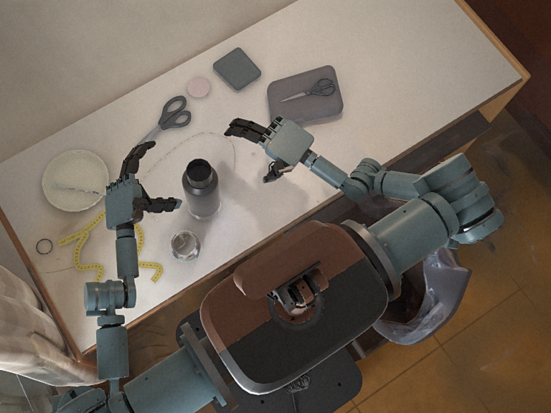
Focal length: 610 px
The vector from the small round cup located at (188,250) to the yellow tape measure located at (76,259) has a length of 32 centimetres.
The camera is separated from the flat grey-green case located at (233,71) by 182 centimetres.
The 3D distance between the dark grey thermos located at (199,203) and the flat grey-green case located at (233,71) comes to 48 centimetres.
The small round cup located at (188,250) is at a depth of 161 centimetres.
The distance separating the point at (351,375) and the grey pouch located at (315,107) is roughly 89 centimetres.
